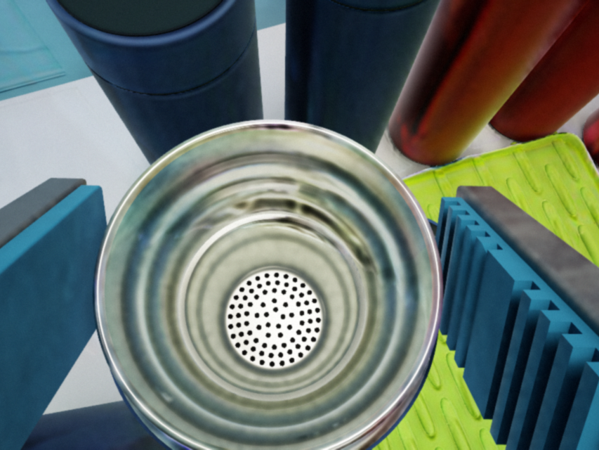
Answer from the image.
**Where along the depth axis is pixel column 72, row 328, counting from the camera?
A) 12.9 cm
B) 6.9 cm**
B

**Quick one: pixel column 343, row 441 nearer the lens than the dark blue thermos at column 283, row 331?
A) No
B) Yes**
B

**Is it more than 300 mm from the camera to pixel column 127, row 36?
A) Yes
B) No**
B

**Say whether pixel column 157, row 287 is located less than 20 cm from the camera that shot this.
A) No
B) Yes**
B

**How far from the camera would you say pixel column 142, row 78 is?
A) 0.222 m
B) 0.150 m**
B

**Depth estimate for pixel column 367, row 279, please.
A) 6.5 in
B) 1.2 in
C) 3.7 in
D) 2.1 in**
C

